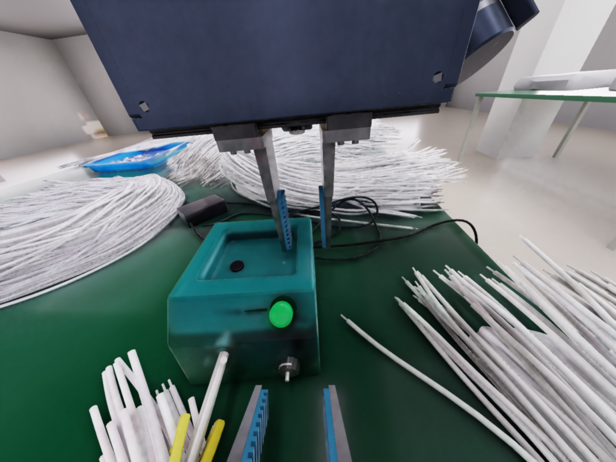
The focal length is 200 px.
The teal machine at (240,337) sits 4.9 centimeters from the gripper's fingertips.
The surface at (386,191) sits 30.2 centimeters from the gripper's fingertips.
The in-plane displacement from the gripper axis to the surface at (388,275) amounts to 9.6 centimeters right and 4.0 centimeters up.
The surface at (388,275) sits 15.4 centimeters from the gripper's fingertips.
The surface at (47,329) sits 27.0 centimeters from the gripper's fingertips.
